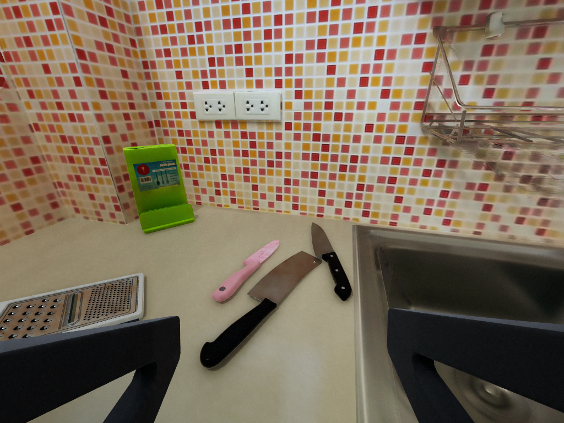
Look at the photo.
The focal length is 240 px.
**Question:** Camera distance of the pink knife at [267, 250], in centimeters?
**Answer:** 53.4 centimeters

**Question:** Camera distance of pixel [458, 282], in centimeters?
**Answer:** 57.8 centimeters

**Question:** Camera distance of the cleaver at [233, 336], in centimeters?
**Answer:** 32.1 centimeters

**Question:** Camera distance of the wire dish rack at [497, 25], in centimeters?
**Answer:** 43.5 centimeters

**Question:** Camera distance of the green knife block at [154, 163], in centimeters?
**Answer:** 61.2 centimeters

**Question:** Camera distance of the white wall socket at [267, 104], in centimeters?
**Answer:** 59.8 centimeters

